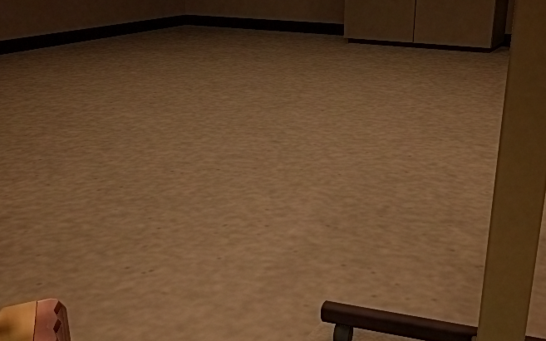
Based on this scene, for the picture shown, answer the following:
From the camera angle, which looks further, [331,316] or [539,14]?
[331,316]

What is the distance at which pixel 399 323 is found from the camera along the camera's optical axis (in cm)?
127.0

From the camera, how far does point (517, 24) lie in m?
0.578

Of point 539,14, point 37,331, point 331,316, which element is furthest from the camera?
point 331,316

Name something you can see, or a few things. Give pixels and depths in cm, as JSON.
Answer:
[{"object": "wheeled stand", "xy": [518, 124], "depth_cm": 60.3}]

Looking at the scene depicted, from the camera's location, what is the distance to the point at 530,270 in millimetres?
641

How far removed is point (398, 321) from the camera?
1.270 meters

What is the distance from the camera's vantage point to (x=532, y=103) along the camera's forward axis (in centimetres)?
59.4

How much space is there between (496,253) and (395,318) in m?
0.662

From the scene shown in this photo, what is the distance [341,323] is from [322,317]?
0.040 metres

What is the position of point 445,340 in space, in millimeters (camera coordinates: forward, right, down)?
(1248, 326, 322)

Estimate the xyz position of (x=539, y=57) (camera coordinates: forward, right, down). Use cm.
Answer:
(58.0, 23.4, -9.9)

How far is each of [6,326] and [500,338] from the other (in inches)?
25.29

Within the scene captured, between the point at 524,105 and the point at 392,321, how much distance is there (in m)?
0.762

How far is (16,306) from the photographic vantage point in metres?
0.118

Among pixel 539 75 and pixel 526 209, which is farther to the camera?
pixel 526 209

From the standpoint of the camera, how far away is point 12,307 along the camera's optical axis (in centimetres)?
11.8

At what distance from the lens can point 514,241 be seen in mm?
637
